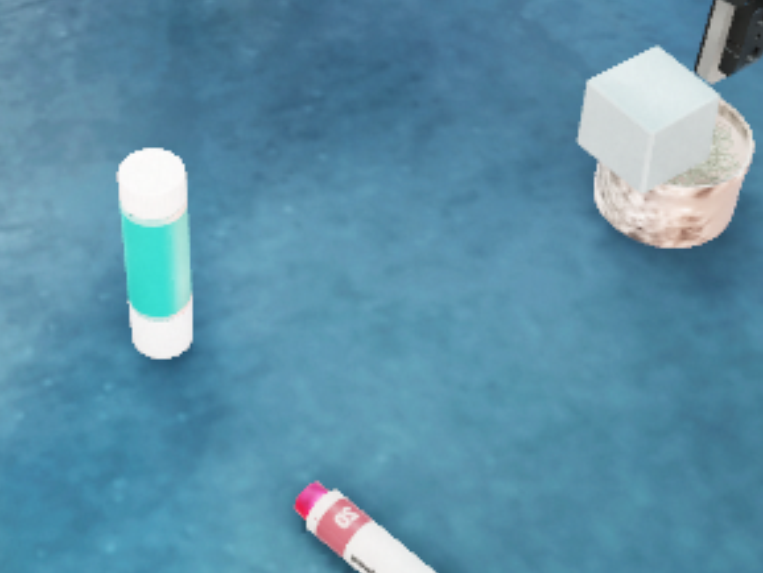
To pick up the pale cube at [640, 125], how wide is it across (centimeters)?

5.7cm

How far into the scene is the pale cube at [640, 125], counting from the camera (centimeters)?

62.7cm

